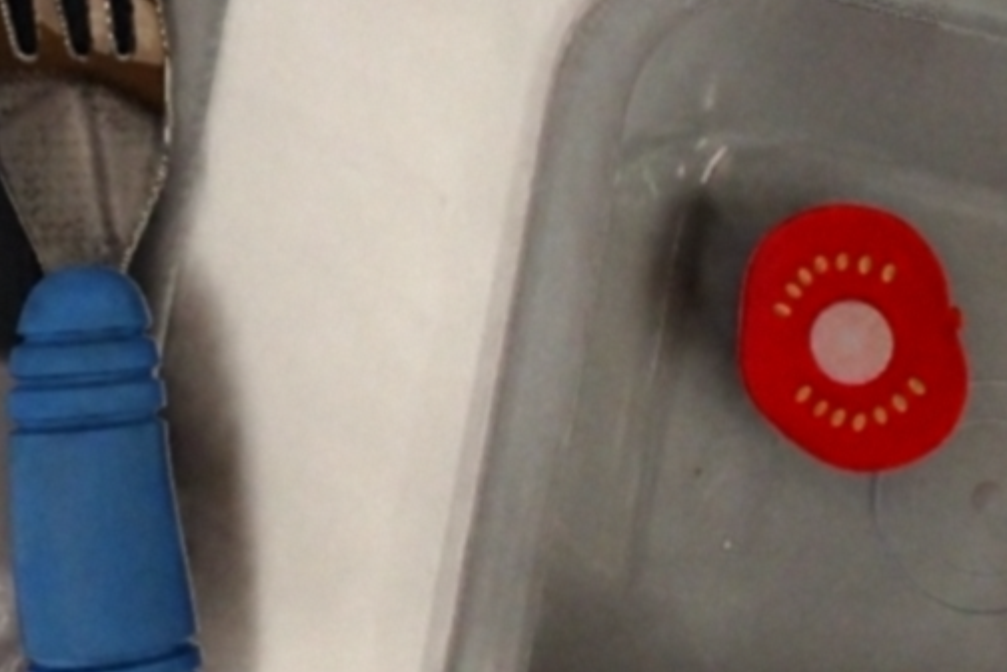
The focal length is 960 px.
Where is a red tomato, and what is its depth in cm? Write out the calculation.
Location: (806, 335)
Endpoints: (837, 204), (863, 471)
Size in the image = sqrt((863 - 837)**2 + (471 - 204)**2) = 268 px
True size ~ 5.7 cm
Distance from the camera = focal length * true size / size in the image = 960 * 5.7 / 268 = 20.4 cm
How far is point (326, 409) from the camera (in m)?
0.149
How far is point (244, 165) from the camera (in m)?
0.146
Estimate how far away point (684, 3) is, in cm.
15.2
